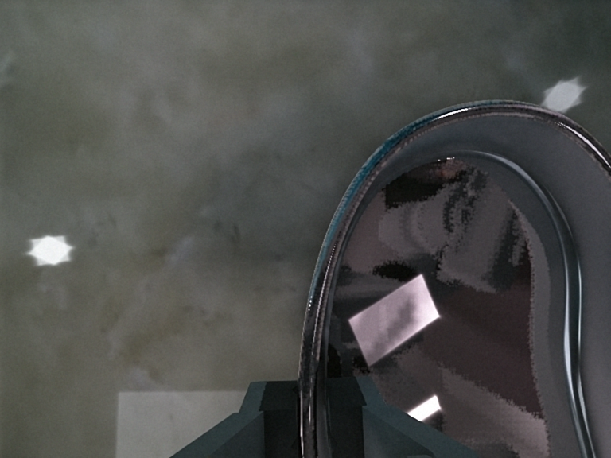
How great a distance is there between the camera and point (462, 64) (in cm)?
11.4

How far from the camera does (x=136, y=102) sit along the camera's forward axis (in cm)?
11.4

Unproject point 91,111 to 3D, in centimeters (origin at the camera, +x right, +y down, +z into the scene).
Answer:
(-9.9, -5.4, 11.4)

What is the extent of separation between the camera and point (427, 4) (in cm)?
11.6

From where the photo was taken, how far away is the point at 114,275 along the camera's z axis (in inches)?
4.27

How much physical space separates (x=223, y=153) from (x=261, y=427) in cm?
10.1

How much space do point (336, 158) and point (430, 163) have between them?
0.126 feet

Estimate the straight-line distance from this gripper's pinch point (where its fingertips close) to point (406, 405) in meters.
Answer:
0.036

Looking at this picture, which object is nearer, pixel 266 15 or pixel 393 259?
pixel 393 259

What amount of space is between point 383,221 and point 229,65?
0.328 feet

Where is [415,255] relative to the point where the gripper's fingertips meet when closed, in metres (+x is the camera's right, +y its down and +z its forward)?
(0.040, -0.045, 0.014)

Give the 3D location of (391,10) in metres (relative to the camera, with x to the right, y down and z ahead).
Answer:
(0.040, -0.102, 0.116)

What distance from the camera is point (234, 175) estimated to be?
0.111 metres

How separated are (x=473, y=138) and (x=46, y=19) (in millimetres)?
201

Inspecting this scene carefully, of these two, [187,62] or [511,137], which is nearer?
[511,137]

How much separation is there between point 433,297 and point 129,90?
0.160 m

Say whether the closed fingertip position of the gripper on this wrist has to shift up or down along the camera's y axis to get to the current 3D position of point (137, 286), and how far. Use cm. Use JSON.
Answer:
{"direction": "up", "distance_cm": 3.0}

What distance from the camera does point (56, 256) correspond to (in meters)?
0.109

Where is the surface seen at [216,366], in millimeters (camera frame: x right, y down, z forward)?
(-38, 58, 105)

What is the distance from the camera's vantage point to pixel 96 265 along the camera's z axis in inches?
4.29

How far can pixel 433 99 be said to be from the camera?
113 millimetres

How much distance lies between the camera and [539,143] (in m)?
0.094

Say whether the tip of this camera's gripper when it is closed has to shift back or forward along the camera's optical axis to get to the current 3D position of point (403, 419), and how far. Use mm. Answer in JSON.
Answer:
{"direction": "back", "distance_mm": 24}

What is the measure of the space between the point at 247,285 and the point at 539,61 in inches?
6.57

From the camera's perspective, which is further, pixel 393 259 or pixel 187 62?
pixel 187 62
